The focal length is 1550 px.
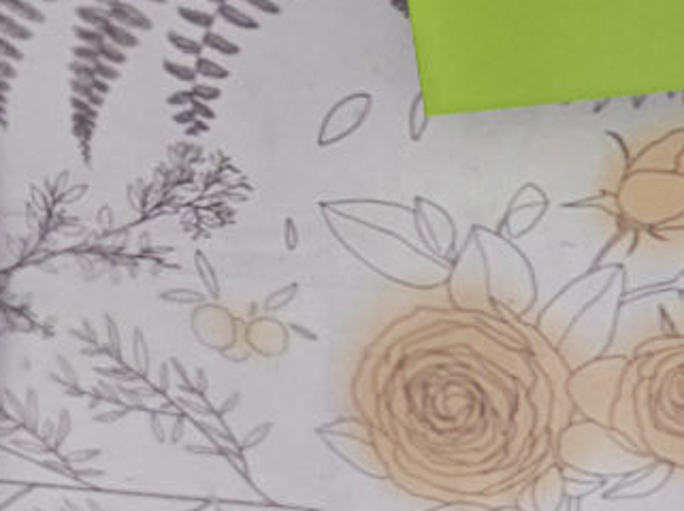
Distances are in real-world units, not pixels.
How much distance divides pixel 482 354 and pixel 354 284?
0.026 meters

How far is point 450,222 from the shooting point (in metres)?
0.275

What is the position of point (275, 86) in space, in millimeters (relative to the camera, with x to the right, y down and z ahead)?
(-12, -30, 274)

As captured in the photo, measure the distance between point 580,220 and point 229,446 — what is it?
0.084 m

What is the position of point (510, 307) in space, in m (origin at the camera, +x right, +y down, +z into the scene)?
(0.029, 0.009, 0.278)

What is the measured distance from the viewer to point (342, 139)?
0.274m

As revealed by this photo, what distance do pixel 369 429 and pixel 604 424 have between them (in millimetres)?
43

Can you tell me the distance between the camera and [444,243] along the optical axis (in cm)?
27.7

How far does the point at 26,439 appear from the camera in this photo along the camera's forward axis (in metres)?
0.317

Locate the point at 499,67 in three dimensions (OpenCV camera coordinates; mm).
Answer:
(23, -28, 236)

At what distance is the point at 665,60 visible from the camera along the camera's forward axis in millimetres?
230

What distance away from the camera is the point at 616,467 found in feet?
0.932

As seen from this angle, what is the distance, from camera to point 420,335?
28.4cm

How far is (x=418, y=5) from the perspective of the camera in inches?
9.30

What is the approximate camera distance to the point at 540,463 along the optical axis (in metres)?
0.288

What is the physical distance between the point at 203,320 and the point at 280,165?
3.6 cm
